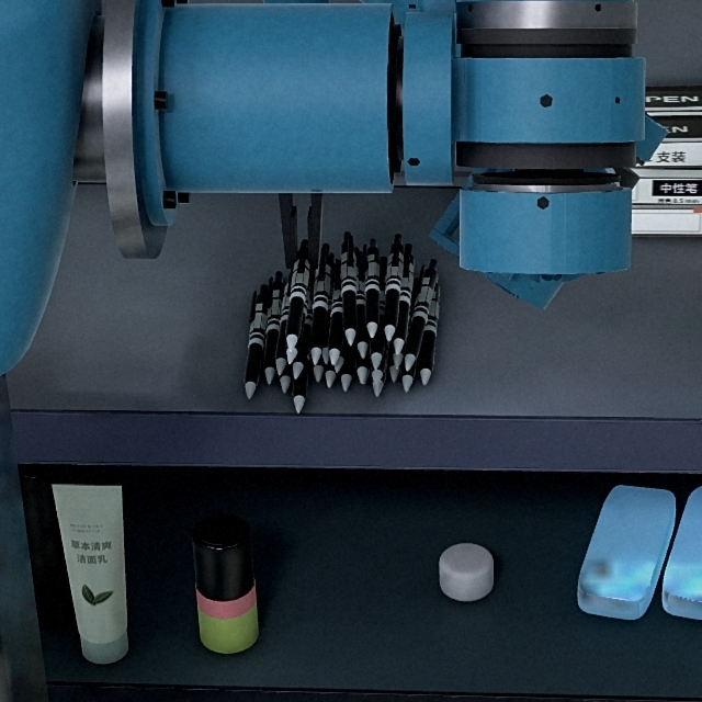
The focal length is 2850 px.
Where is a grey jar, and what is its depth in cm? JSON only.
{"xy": [459, 578], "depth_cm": 228.7}
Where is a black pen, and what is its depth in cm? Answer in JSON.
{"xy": [293, 324], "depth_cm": 204.6}
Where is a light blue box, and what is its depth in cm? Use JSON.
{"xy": [619, 548], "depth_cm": 230.5}
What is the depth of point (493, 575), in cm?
230.5
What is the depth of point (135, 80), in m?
1.480
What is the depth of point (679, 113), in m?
2.224
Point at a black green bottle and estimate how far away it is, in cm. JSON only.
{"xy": [229, 593], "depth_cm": 222.4}
